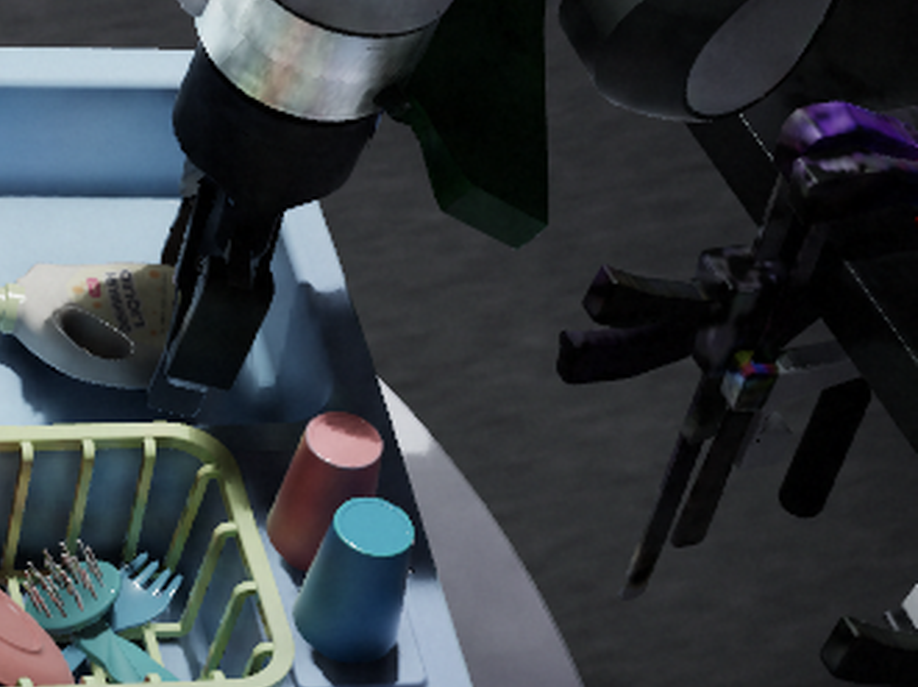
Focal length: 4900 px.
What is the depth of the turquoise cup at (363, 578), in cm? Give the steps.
Physical size ≈ 6.4 cm
Endpoints: (328, 658), (396, 506)
Apparent size = √((396 - 328)² + (658 - 506)²) = 167 px
Distance = focal length × physical size / apparent size = 4900 × 6.4 / 167 = 187.8 cm
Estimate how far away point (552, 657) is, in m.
2.009
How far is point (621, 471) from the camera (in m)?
3.663
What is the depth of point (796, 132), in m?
2.271
